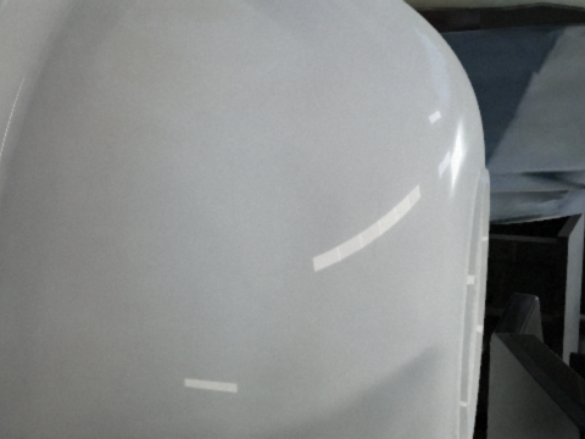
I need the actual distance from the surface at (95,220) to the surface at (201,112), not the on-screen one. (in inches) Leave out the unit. 0.9
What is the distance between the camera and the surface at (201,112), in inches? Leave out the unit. 4.3
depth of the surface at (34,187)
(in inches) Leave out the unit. 4.1
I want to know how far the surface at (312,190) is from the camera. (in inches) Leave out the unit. 4.4
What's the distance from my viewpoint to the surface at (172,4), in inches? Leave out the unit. 4.7
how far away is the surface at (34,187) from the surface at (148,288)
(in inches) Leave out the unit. 0.9
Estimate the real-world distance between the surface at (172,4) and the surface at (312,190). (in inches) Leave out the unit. 1.6
